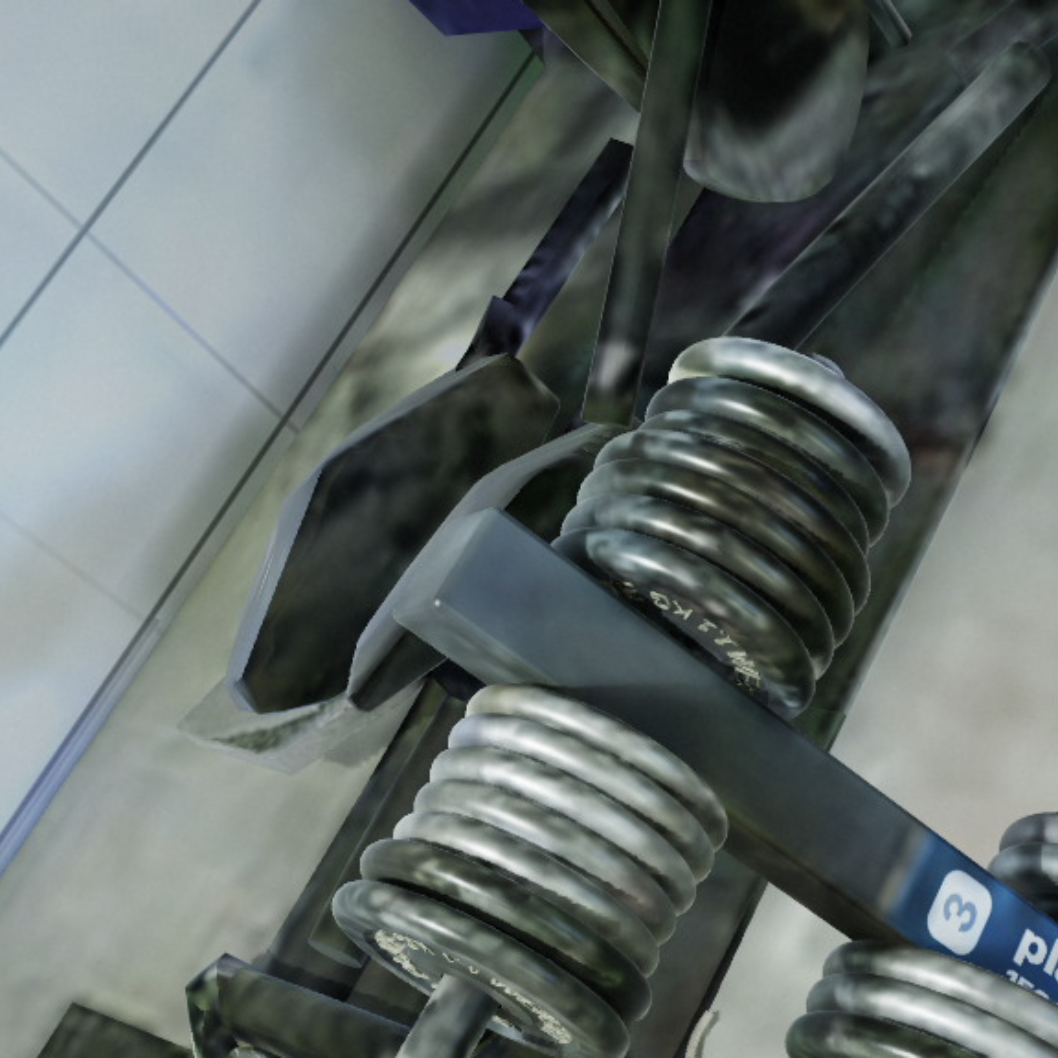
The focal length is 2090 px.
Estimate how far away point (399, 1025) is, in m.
2.196
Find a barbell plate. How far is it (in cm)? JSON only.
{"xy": [485, 768], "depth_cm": 82.9}
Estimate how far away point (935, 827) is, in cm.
211.8
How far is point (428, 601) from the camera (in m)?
0.837
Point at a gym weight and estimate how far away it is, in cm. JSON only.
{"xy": [570, 1025], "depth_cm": 80.6}
